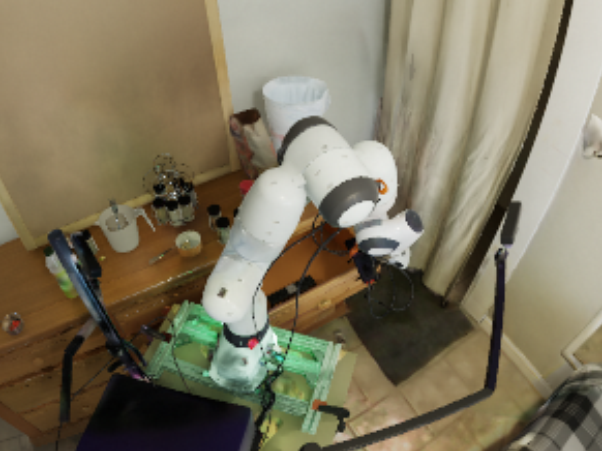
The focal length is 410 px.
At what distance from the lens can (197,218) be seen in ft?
4.655

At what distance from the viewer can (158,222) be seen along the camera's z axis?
1399 millimetres

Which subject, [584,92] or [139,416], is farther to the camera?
[584,92]

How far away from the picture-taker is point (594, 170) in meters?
1.275

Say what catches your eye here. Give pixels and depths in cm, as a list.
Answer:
- wooden furniture (15, 396): 120.4 cm
- white plastic measuring jug (116, 241): 123.3 cm

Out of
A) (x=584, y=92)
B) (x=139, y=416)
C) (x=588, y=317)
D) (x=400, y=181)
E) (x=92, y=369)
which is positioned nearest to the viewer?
(x=139, y=416)

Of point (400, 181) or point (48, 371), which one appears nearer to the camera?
point (48, 371)

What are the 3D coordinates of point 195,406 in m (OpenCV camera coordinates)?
(-0.229, 0.419, 0.852)

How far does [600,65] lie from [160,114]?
1.552 metres

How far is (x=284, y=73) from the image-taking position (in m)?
1.626

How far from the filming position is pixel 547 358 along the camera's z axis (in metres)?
1.755

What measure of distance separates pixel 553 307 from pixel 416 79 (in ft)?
3.949

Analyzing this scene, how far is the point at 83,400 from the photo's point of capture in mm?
1447

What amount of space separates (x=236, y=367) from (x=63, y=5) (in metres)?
1.134

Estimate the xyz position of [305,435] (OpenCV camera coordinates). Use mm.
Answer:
(30, 557, 994)

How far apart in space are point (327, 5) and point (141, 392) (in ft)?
5.094

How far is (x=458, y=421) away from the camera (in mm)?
1750

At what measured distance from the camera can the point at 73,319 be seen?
3.583 ft
